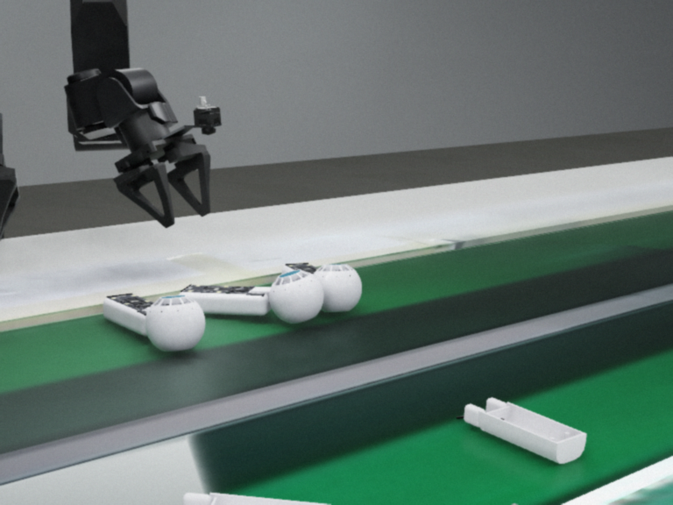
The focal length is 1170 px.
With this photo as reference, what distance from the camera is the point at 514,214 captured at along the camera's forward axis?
2085 millimetres

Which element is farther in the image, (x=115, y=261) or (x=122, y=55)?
(x=122, y=55)

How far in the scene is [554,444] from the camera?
1038 mm

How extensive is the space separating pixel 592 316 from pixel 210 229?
2.082 feet

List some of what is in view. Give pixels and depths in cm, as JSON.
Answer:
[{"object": "white handheld fan", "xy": [294, 307], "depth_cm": 138.1}, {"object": "white casing", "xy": [535, 431], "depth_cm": 110.1}]

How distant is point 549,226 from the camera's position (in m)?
2.00

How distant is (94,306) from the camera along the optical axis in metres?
1.41

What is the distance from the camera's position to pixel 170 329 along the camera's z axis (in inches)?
49.36

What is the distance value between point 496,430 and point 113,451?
0.35 meters

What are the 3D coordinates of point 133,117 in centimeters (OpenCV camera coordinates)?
(-25.3, -16.9, 146.5)

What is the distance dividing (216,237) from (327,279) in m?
0.40

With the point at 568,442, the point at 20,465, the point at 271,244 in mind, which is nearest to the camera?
the point at 20,465

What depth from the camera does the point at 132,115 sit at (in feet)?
4.81

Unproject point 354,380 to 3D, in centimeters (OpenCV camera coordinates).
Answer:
(1.9, 13.4, 122.5)

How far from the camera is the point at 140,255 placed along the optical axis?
165.4 centimetres

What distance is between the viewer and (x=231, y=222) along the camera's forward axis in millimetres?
1897

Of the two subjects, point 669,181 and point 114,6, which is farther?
point 669,181

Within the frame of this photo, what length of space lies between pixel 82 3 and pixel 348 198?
0.62 m
